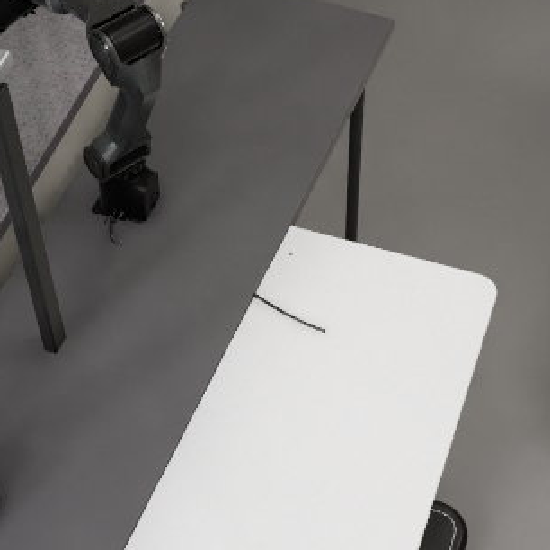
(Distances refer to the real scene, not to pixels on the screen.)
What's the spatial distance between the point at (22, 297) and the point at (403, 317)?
0.6 metres
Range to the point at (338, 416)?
2.1 metres
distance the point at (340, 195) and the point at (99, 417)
1.4 metres
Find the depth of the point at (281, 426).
2.1 metres
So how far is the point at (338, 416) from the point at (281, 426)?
0.1 metres
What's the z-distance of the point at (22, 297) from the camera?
2.2 metres
